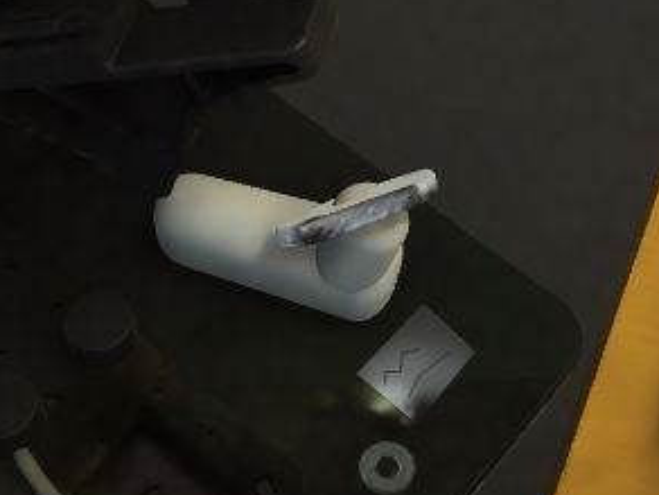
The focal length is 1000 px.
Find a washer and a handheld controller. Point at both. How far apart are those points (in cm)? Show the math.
Washer: pixel (389, 453), depth ≈ 35.7 cm
Handheld controller: pixel (301, 240), depth ≈ 33.2 cm
Difference in the image plane ≈ 8.0 cm
Depth difference = 35.7 − 33.2 = 2.5 cm
Distance = √(difference in the image plane² + depth difference²) = √(8.0² + 2.5²) = 8.4 cm
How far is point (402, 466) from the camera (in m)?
0.355
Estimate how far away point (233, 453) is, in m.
0.342
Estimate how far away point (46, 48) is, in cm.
24.0
